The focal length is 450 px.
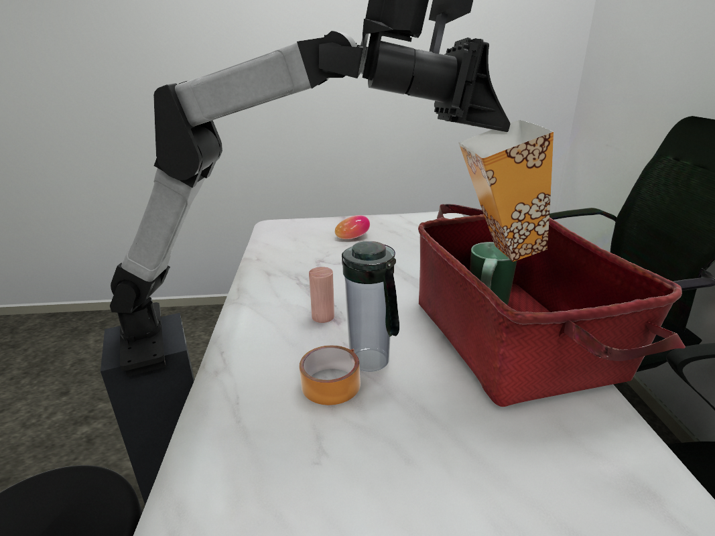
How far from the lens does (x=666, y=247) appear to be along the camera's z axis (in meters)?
1.31

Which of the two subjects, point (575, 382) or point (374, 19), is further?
point (575, 382)

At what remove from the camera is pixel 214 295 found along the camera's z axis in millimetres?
2339

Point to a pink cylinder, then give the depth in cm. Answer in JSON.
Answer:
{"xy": [315, 279], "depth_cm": 83.5}

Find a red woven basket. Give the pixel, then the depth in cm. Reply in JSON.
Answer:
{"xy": [592, 295], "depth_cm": 78.6}

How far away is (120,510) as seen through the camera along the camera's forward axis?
42.46 inches

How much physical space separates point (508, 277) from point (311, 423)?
46.0cm

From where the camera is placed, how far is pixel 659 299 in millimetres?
610

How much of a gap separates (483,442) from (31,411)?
177.4 cm

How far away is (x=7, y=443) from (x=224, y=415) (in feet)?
4.59

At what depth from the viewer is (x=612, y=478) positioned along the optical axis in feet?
1.84

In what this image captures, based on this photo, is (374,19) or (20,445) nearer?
(374,19)

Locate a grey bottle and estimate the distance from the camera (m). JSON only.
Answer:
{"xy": [376, 271], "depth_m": 0.655}

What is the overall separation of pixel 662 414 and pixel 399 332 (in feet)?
4.27

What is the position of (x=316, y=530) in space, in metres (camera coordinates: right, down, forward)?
(-0.045, 0.291, 0.503)

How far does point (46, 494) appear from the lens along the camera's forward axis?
1116mm

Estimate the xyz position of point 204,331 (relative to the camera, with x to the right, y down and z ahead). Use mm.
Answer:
(-724, 303, 2133)

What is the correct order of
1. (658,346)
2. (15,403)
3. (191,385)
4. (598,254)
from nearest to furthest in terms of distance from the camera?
(658,346) → (598,254) → (191,385) → (15,403)

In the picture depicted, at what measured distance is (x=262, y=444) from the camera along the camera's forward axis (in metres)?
0.61

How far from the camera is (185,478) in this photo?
567 mm
